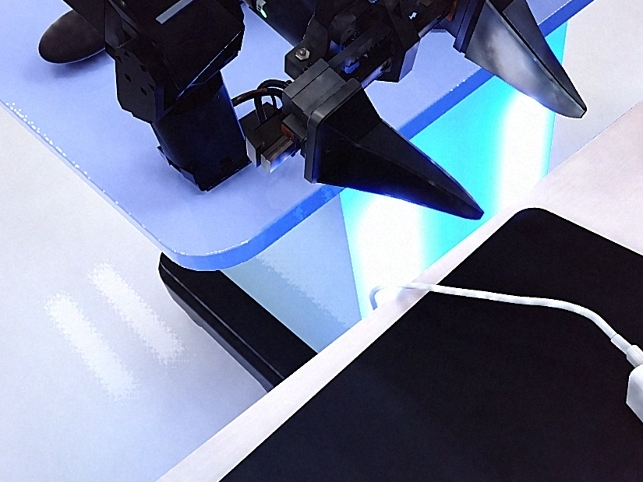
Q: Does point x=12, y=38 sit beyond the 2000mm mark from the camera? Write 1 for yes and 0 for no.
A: 0
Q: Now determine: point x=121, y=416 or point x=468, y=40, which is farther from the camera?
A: point x=121, y=416
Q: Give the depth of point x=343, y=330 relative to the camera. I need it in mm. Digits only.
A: 1023
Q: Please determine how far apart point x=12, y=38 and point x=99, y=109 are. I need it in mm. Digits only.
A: 216
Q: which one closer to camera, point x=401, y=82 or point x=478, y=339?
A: point x=478, y=339
